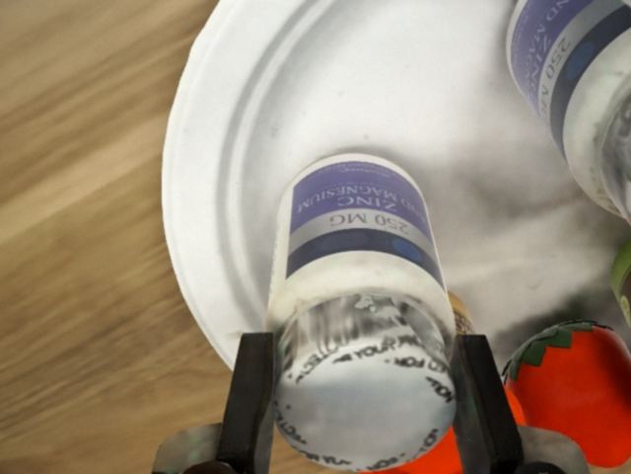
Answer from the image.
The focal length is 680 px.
Please tell me the depth of the spot at (43, 157) as seen from the camera. In metres, please. 0.212 meters
Camera-to-spot at (290, 98) range? In metres, please. 0.197 meters
Checking: how far is the spot at (487, 310) from my camera right now? In metres, please. 0.237 meters
distance from camera to the spot at (622, 210)? In metres, please. 0.126 meters
